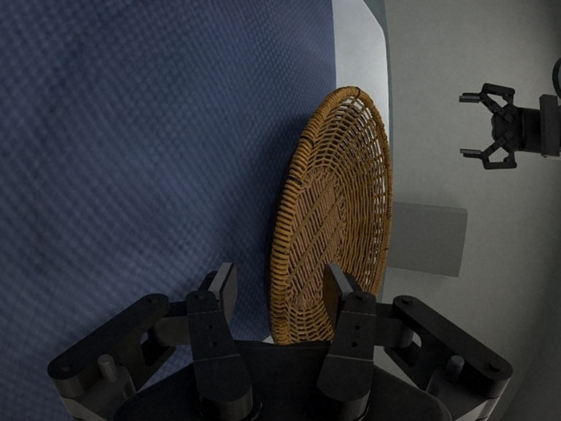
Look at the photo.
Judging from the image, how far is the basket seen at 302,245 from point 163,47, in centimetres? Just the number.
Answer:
20
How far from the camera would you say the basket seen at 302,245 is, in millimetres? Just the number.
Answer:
264
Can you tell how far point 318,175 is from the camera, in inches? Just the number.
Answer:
11
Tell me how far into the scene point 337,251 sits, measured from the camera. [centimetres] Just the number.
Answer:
34
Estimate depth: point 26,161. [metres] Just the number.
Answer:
0.08
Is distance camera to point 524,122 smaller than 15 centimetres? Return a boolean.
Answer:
False
